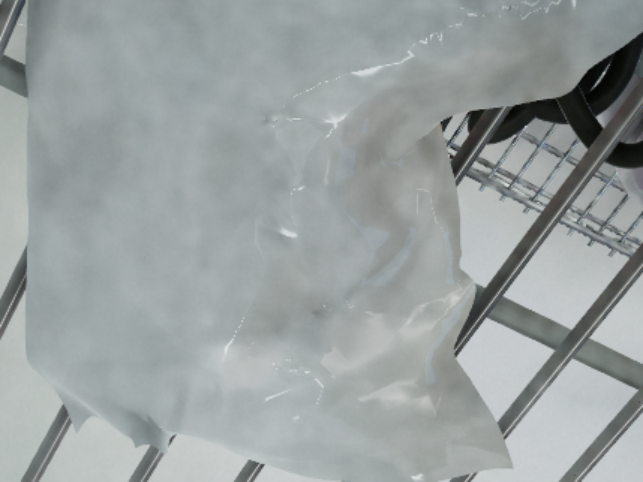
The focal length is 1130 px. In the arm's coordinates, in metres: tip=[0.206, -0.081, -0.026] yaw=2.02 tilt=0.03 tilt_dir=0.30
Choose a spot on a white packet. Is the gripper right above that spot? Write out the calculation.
White packet: pixel (242, 304)
Spot straight below the gripper: (256, 330)
Error right in the picture ≈ -0.003 m
Error up in the picture ≈ 0.006 m
Picture right, in the arm's axes = (cos(yaw), sin(yaw)) = (cos(2.02), sin(2.02)) = (-0.434, 0.901)
Picture up, in the arm's axes = (-sin(yaw), cos(yaw)) = (-0.901, -0.434)
Move = error right · picture right + error up · picture up = -0.003 · (-0.434, 0.901) + 0.006 · (-0.901, -0.434) = (-0.004, -0.005) m
Goal = tip + move = (0.206, -0.081) + (-0.004, -0.005) = (0.202, -0.086) m
Length of the move = √((-0.004)² + (-0.005)²) = 0.006 m
Lined up (within 0.02 m)? 0.006 < 0.02, so yes
